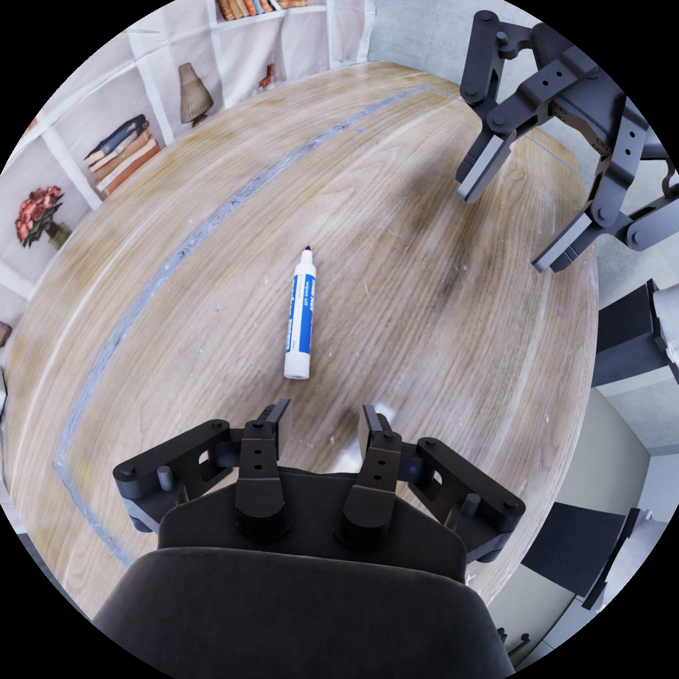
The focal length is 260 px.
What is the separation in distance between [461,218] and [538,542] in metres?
0.577

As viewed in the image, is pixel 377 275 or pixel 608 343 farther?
pixel 608 343

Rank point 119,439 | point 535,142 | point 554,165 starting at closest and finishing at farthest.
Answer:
point 119,439
point 554,165
point 535,142

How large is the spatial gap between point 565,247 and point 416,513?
0.118 meters

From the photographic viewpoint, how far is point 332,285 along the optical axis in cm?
22.0

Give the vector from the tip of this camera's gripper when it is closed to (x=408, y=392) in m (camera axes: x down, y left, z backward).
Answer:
(-0.006, -0.062, -0.046)

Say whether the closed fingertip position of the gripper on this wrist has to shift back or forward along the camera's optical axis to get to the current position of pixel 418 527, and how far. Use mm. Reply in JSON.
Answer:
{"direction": "back", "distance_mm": 94}

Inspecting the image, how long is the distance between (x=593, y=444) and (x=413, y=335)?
186.2 cm

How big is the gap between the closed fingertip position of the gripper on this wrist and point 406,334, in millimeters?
102

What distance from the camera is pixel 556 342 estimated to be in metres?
0.216

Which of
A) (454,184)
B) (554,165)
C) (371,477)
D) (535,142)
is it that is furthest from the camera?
(535,142)

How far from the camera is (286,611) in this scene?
0.015m

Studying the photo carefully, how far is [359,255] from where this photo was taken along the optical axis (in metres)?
0.231

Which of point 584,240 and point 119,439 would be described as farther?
point 119,439

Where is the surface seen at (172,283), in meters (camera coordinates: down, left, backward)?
(-0.055, 0.164, -0.215)

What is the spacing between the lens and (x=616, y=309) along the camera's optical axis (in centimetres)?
37.5

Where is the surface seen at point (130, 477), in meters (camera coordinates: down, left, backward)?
(0.043, 0.065, -0.054)

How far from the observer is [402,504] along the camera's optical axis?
66 millimetres

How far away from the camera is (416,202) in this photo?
0.259 meters

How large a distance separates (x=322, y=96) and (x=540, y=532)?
959 mm

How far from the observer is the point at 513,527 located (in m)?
0.053

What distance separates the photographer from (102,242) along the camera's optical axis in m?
0.232

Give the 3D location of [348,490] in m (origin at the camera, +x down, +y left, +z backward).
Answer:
(0.047, -0.003, -0.072)

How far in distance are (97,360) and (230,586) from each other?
293mm

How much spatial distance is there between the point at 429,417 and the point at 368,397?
52mm

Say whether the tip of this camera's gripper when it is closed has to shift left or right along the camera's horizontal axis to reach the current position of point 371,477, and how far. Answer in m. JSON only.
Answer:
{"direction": "right", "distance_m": 0.018}

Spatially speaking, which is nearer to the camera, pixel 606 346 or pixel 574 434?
pixel 574 434
